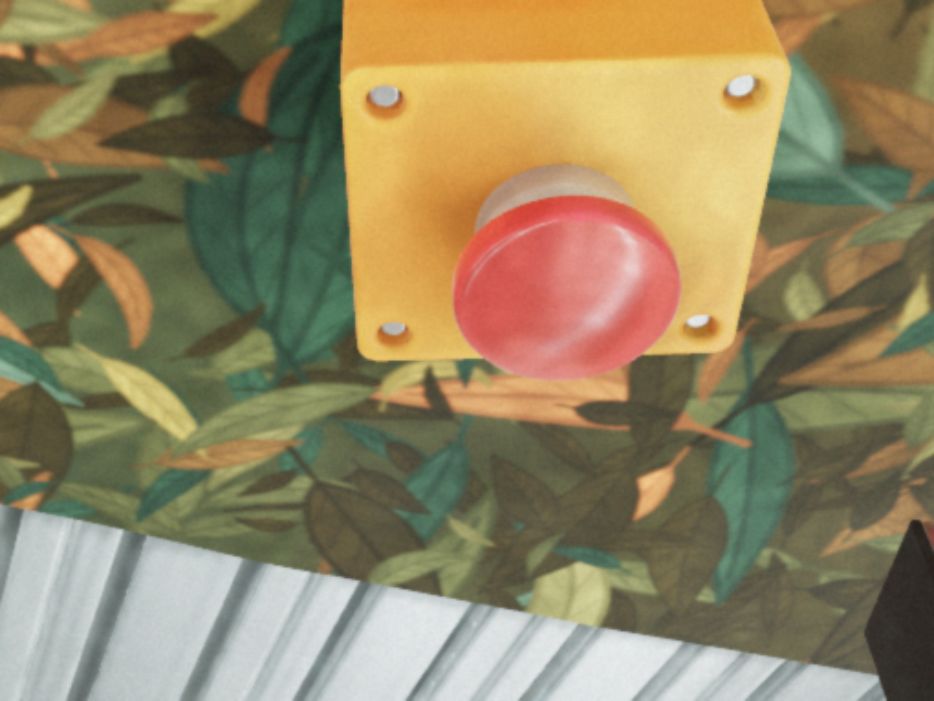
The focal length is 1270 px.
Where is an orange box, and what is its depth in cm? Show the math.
Pixel: (596, 48)
Edge pixels: (344, 145), (778, 132)
Size in the image = sqrt((778 - 344)^2 + (145 - 132)^2) = 434 px
Physical size ≈ 7.5 cm
Distance = focal length * physical size / size in the image = 1270 * 7.5 / 434 = 21.9 cm
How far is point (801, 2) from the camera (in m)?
0.27
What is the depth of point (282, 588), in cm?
42.5
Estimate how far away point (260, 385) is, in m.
0.35
